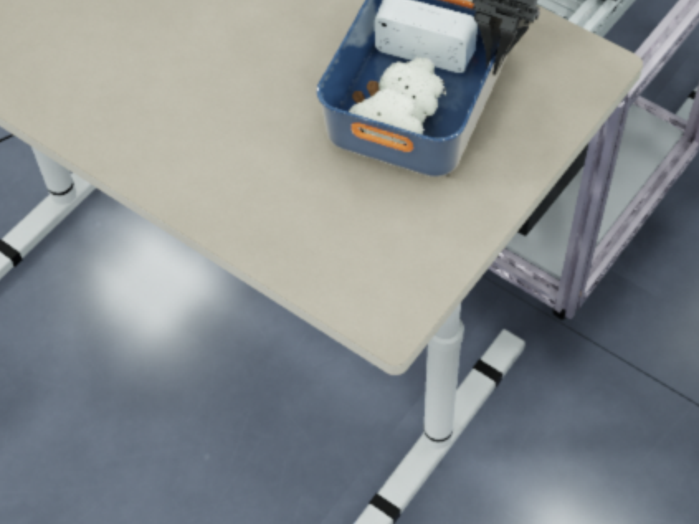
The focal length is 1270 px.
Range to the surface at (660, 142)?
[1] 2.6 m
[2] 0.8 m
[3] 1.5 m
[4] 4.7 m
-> [1]
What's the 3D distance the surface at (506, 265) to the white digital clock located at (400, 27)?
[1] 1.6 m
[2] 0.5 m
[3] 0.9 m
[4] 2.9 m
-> [3]
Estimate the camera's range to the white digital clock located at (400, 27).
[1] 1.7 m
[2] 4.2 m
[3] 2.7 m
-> [1]
